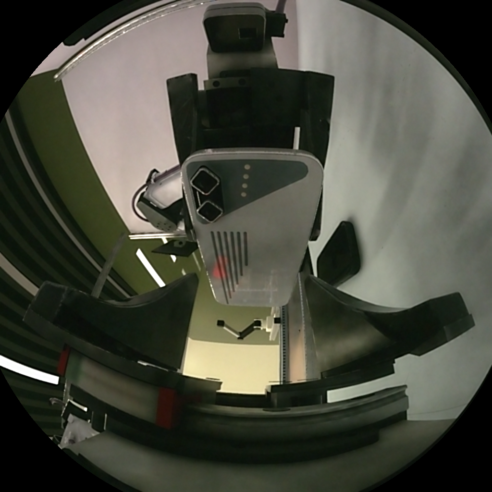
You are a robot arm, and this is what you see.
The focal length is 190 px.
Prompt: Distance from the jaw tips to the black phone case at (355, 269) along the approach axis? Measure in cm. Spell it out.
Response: Four centimetres.

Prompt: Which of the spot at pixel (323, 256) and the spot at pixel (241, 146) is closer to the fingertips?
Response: The spot at pixel (241, 146).

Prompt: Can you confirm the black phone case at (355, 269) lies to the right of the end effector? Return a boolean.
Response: True

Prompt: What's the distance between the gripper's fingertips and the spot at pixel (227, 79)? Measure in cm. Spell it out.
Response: Fifteen centimetres.

